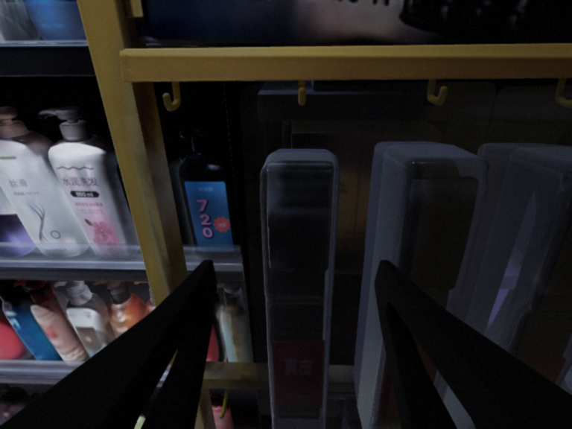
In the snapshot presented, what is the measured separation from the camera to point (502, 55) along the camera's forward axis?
18.8cm

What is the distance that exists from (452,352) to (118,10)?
0.240 metres

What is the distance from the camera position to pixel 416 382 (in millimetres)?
93

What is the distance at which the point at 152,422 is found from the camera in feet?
0.289

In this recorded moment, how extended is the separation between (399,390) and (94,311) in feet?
2.047

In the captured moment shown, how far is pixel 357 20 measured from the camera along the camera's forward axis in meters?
0.213

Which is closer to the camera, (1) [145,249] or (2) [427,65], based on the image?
(2) [427,65]

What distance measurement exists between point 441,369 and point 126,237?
1.576ft

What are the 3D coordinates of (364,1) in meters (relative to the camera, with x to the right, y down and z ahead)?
(0.055, -0.149, 0.210)

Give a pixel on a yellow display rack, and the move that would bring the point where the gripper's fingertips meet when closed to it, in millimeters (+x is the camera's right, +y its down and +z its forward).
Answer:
[144, 173], offset (-111, -53, 112)

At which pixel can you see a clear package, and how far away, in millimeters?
[296,375], 226 millimeters

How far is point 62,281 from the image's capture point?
0.548m

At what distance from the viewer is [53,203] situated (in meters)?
0.435

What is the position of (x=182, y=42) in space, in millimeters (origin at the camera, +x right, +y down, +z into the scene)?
(-69, -115, 202)

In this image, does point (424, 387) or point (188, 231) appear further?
point (188, 231)

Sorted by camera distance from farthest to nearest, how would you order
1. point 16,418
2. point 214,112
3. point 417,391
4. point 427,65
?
point 214,112
point 427,65
point 417,391
point 16,418

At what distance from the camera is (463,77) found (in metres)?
0.190

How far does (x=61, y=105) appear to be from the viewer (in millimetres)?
749

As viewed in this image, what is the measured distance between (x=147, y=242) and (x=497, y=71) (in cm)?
28.3
